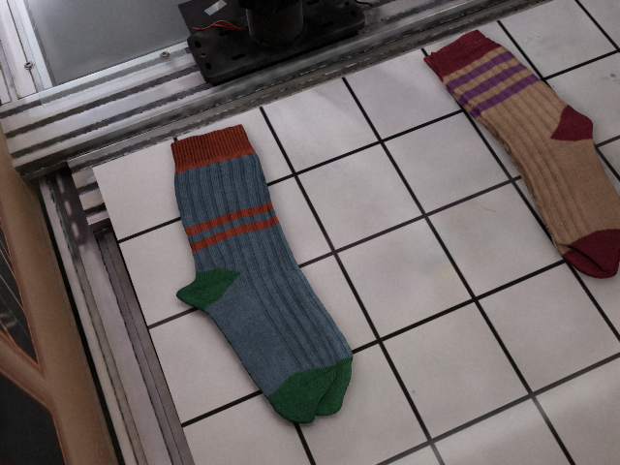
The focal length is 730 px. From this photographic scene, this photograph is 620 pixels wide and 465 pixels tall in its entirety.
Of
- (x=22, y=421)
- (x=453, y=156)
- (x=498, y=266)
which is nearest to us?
(x=22, y=421)

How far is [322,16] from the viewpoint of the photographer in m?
0.845

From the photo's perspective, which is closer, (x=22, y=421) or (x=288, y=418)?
(x=22, y=421)

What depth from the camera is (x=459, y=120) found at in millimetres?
787

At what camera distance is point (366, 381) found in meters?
0.653

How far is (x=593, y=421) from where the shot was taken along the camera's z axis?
2.065 feet

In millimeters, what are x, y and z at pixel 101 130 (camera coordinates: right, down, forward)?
(-229, -112, 800)

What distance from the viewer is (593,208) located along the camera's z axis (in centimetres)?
71.8

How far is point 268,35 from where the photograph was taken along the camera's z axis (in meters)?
0.805

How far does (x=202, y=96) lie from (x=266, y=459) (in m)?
0.405

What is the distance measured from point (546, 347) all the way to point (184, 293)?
13.28 inches

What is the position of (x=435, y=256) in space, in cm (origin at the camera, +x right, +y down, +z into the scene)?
(12.2, 2.3, 71.0)

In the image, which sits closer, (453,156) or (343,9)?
(453,156)

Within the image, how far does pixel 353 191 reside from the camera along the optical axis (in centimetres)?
74.9

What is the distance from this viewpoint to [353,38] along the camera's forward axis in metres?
0.851

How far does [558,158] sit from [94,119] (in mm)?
498

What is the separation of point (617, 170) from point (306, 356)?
1.234 feet
